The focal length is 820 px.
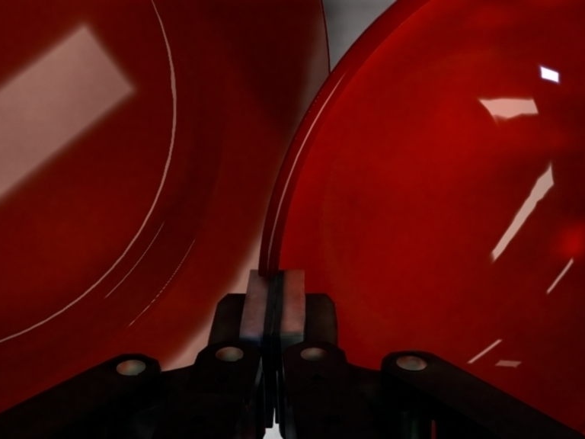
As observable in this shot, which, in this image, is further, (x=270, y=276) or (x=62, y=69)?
(x=62, y=69)

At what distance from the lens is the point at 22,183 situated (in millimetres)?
261

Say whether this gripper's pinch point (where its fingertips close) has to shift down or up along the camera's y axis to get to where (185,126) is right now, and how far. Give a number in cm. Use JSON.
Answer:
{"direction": "up", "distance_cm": 5.2}

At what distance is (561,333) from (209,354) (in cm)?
16.6

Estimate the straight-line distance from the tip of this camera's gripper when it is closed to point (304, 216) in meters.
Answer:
0.047

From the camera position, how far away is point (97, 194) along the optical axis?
273 millimetres

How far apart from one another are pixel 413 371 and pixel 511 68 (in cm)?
14.4

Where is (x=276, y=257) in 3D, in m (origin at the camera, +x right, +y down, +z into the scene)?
(-0.004, 0.009, 0.190)

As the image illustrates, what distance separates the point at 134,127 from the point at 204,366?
0.457 ft

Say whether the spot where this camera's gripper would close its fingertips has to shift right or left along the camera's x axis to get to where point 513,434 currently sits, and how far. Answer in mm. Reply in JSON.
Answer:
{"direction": "right", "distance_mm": 38}

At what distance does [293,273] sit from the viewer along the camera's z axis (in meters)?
0.192

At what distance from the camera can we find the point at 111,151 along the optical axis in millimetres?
272

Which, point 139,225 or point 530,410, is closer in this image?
point 530,410

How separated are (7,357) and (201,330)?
6.5cm

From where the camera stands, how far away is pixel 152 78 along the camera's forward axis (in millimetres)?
271

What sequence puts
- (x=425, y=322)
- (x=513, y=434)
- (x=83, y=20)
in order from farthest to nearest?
(x=425, y=322) → (x=83, y=20) → (x=513, y=434)

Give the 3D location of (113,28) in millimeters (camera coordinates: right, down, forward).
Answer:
(-57, -61, 261)

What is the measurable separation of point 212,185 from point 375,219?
0.188ft

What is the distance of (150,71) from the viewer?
0.270 metres

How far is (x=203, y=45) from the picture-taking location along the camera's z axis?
26.9 centimetres

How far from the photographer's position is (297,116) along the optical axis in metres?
0.279

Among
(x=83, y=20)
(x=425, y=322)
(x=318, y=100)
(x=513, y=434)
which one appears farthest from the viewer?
(x=425, y=322)

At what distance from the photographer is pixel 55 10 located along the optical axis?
252 mm

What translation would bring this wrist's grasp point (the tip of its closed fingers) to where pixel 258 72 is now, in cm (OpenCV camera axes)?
(-0.8, -6.9, 7.0)

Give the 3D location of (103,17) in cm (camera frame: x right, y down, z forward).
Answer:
(-6.0, -6.4, 25.9)

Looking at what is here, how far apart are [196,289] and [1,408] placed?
7.3 centimetres

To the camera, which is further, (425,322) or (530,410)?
(425,322)
